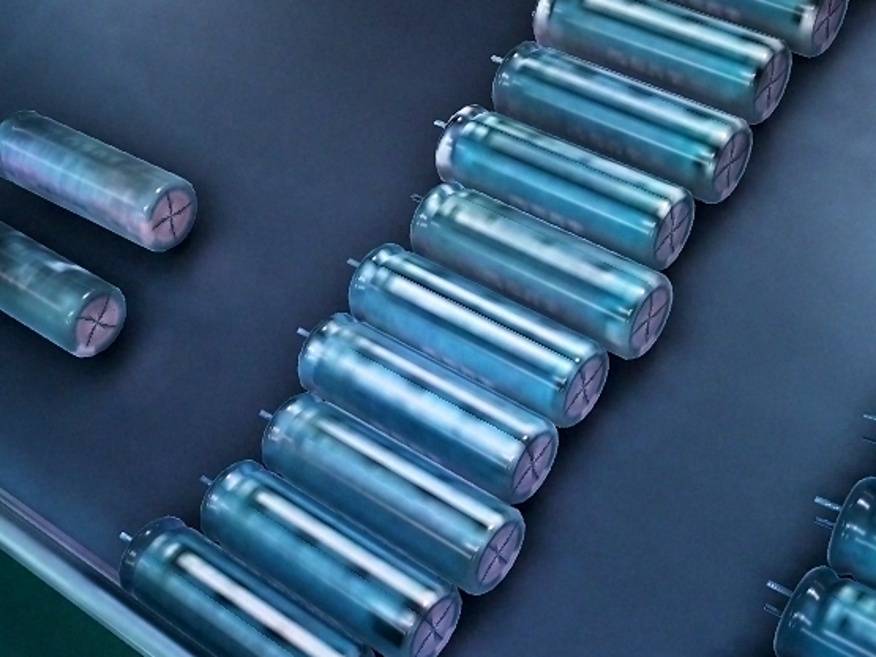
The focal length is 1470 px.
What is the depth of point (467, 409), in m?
0.210
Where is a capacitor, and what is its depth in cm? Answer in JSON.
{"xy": [409, 602], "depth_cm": 20.0}
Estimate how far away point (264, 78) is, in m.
0.270
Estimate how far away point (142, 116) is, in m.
0.276
